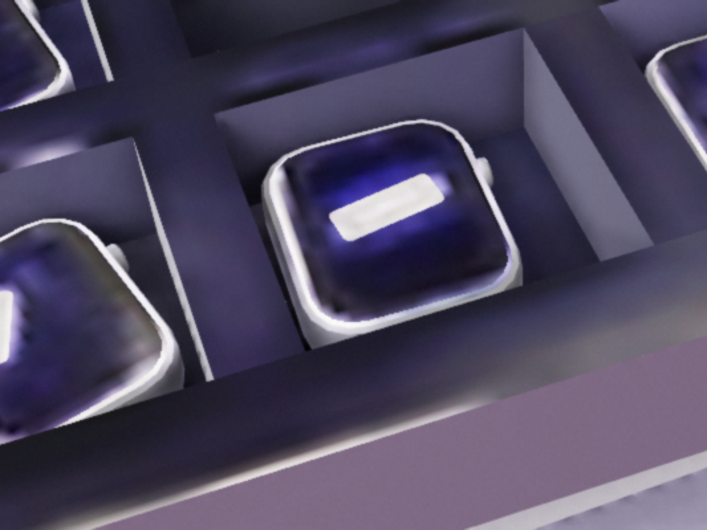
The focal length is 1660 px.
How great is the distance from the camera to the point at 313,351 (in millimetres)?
264

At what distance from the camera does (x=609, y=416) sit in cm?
26.8

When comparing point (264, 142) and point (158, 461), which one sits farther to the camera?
point (264, 142)

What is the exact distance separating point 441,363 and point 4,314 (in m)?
0.08

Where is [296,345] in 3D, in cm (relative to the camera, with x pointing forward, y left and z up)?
(26.5, 0.9, -1.3)

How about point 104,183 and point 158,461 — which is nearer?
point 158,461

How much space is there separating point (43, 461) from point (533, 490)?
0.08 metres

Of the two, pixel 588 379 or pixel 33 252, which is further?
pixel 33 252

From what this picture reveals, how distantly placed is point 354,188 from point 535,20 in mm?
48

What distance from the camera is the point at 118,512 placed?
0.25 meters

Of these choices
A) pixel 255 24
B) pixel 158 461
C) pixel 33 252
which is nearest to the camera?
pixel 158 461

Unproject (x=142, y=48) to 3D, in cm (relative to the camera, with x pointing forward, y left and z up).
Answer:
(31.5, 4.0, 4.1)

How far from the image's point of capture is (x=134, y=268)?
0.31m

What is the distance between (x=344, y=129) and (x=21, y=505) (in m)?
0.10

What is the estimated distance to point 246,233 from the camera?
0.925ft

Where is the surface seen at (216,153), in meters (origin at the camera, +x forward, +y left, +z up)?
(0.295, 0.024, 0.020)

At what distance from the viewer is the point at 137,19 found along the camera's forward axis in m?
0.32

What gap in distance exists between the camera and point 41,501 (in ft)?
0.82

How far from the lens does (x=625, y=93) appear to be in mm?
297

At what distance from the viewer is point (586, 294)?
10.52 inches

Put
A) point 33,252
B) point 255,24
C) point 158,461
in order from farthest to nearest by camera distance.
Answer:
point 255,24
point 33,252
point 158,461

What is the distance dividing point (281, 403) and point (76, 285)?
0.05m

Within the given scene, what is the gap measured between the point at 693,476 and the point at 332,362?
38.1 centimetres
